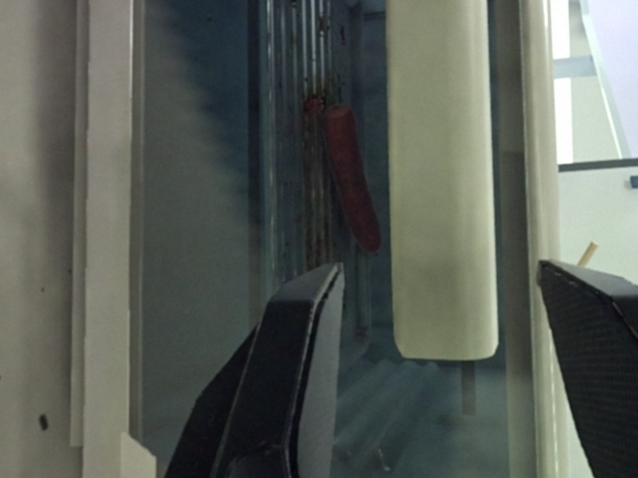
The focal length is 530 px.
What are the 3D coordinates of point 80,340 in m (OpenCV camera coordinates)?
(-0.082, 0.035, 0.194)

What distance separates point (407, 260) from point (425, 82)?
41mm

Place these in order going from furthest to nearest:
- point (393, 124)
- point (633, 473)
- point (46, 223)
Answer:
1. point (46, 223)
2. point (393, 124)
3. point (633, 473)

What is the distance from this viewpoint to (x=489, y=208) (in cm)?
12.0

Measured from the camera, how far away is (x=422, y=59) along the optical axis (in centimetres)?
11.5

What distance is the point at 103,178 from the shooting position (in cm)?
18.5

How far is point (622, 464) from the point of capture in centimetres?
6.9

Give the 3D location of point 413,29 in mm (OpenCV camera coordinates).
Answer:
(22, -48, 116)

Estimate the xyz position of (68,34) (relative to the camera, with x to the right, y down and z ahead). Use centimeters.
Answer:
(-9.9, -8.2, 21.5)

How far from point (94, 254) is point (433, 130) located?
128 millimetres

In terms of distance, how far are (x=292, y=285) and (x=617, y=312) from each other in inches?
1.95

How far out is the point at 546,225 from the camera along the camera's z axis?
0.142m

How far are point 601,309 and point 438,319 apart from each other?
0.149 ft

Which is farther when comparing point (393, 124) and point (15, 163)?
point (15, 163)

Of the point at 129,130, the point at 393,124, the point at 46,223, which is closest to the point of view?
the point at 393,124

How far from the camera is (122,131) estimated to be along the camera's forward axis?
7.19 inches

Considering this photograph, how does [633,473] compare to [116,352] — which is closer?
[633,473]

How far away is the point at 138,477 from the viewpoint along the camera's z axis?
0.590 feet

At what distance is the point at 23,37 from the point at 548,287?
0.198 m

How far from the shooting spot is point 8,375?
0.193 meters

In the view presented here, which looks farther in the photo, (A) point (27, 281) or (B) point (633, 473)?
(A) point (27, 281)

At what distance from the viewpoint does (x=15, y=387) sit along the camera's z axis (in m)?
0.196

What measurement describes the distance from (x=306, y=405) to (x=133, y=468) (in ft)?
0.460
